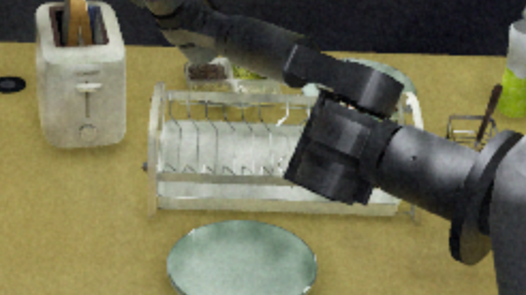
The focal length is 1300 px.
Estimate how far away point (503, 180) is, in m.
1.478
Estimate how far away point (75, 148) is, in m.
2.106
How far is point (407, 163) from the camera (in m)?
1.605
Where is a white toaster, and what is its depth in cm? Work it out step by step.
Pixel: (80, 69)
Edges: (36, 73), (125, 73)
Size in pixels = 125 - 36 = 89 px
True size ~ 14.2 cm
Distance = focal length * true size / size in pixels = 1300 * 14.2 / 89 = 207.4 cm
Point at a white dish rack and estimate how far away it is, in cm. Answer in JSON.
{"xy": [152, 146], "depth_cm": 193.1}
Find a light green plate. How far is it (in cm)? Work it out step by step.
Pixel: (221, 268)
Edges: (167, 270), (316, 270)
Size in pixels = 316 - 167 = 149 px
True size ~ 21.1 cm
Distance = focal length * true size / size in pixels = 1300 * 21.1 / 149 = 184.1 cm
